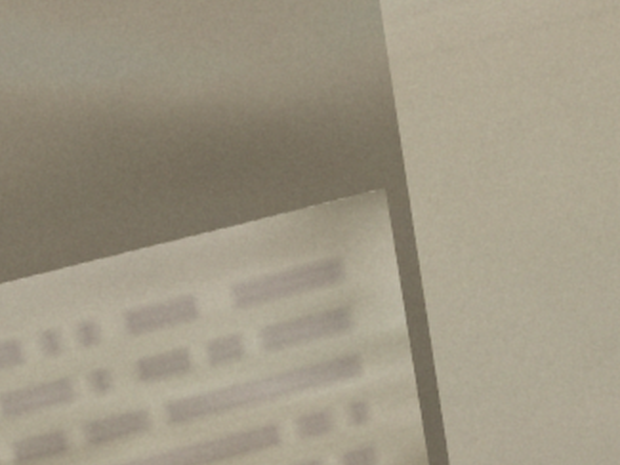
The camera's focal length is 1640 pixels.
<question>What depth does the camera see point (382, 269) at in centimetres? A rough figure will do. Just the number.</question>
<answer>71</answer>
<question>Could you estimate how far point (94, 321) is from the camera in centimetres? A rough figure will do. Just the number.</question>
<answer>69</answer>
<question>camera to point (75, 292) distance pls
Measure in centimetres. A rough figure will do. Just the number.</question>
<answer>68</answer>
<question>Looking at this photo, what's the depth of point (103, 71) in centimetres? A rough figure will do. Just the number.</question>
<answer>65</answer>
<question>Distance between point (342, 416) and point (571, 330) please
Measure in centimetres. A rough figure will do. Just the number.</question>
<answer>11</answer>
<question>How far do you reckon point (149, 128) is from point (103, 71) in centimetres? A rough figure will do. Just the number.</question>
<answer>3</answer>
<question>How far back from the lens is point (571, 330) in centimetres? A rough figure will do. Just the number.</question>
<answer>75</answer>
